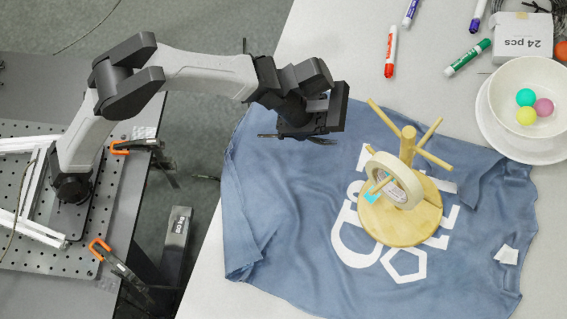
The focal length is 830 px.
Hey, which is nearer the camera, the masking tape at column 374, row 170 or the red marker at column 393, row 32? The masking tape
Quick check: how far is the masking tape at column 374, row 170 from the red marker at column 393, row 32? ~1.4 feet
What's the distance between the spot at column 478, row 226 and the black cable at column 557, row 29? ~1.5 feet
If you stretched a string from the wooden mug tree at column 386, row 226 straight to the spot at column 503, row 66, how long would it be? ~1.3 feet
